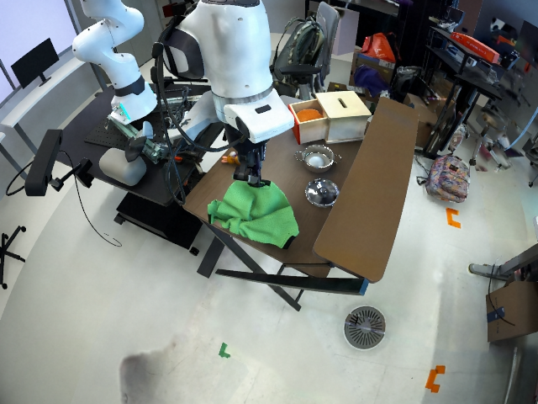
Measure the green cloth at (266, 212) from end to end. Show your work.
Actual size ≈ 17.0 cm
Opposite edges: (223, 196), (297, 224)
Apparent size = sqrt((297 - 223)^2 + (224 - 196)^2) = 79 px
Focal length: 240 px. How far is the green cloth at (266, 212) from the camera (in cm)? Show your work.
Depth = focal length * actual size / apparent size = 240 * 17.0 / 79 = 51.6 cm
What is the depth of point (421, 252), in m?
1.249
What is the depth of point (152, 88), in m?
1.034
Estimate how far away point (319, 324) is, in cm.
108.4
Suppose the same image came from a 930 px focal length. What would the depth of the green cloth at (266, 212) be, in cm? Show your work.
Depth = focal length * actual size / apparent size = 930 * 17.0 / 79 = 200.1 cm
